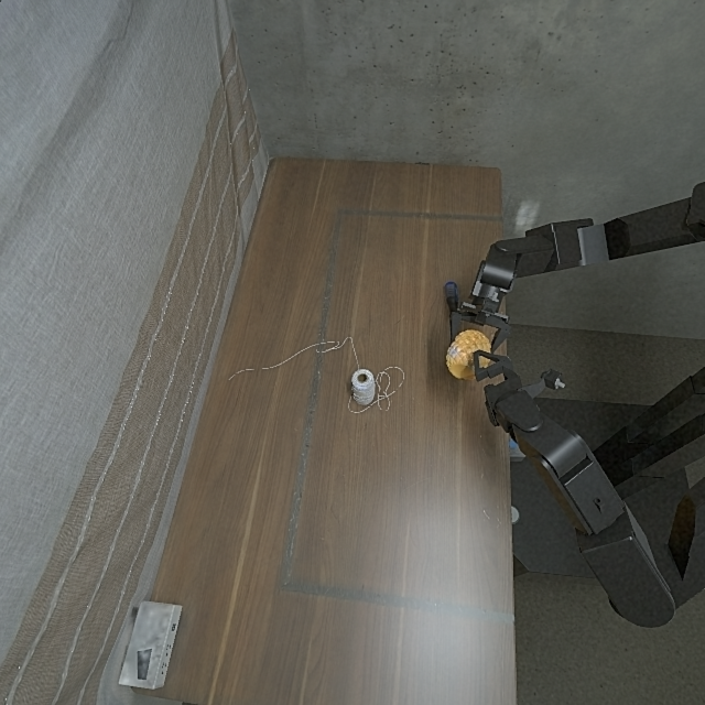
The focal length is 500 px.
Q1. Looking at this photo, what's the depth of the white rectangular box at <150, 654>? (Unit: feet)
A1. 3.1 feet

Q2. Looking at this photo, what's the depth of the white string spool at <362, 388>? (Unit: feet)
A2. 3.7 feet

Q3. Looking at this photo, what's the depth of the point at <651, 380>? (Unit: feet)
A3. 7.0 feet

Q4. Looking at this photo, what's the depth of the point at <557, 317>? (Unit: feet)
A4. 7.2 feet

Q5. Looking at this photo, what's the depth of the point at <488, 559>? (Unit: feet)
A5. 3.4 feet

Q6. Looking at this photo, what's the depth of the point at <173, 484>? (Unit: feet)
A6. 3.6 feet

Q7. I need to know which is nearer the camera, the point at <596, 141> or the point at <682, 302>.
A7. the point at <596, 141>

